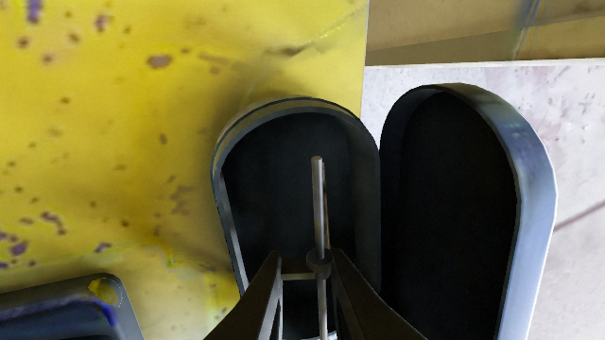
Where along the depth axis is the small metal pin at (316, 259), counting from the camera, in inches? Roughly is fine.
4 inches

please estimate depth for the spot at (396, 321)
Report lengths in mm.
62 millimeters

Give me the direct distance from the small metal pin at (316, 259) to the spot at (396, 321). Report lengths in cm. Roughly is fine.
4 centimeters

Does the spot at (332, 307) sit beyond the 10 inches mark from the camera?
no

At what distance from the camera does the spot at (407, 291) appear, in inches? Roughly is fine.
5 inches

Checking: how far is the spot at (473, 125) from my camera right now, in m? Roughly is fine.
0.08 meters

